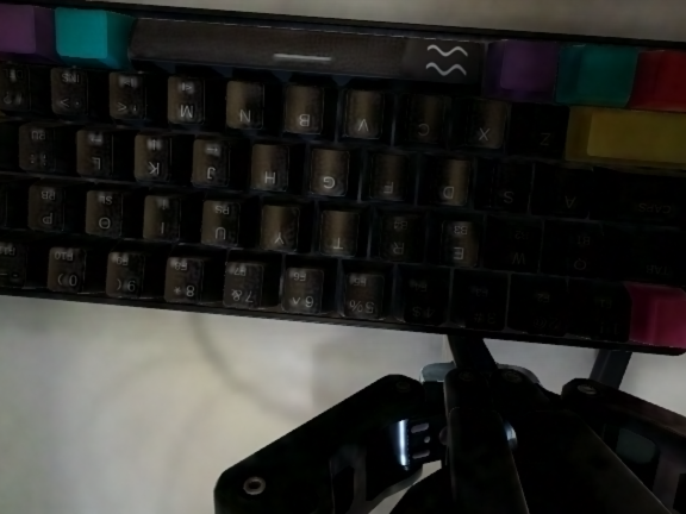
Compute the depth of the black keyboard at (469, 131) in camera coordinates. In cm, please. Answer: about 13.5 cm
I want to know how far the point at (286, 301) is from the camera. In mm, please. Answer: about 138 mm
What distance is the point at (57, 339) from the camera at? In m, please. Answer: about 0.190 m
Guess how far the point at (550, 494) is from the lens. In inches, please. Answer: about 3.2 in
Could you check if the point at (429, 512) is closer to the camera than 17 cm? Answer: yes
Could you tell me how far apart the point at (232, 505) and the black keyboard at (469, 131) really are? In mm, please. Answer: about 117 mm
